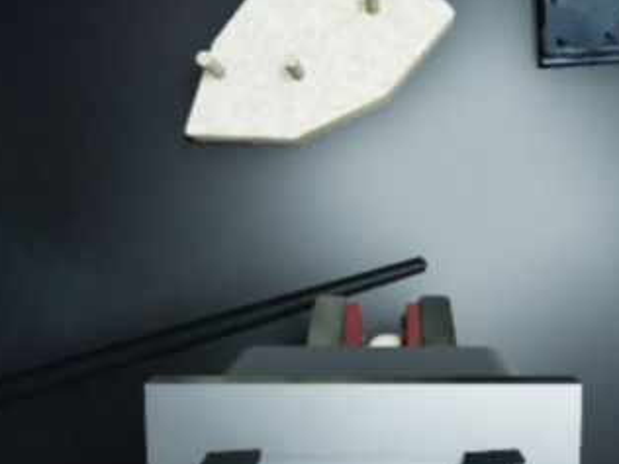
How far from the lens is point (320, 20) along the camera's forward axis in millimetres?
183

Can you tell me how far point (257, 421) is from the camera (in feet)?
0.17

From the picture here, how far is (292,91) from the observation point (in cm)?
18.4

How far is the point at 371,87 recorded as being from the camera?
0.18 m

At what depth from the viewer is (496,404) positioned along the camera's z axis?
0.05 m

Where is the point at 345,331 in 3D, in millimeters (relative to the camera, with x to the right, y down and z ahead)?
(6, 16, 138)

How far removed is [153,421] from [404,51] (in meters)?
0.14

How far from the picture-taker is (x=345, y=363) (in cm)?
6.4

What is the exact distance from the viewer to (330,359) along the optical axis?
0.07 m

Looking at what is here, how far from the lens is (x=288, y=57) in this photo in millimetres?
169

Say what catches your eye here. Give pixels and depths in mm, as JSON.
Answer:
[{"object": "pegged hexagonal block", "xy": [337, 63], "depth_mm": 183}]

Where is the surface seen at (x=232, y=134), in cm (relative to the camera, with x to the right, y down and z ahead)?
(-1.6, -2.1, 18.5)
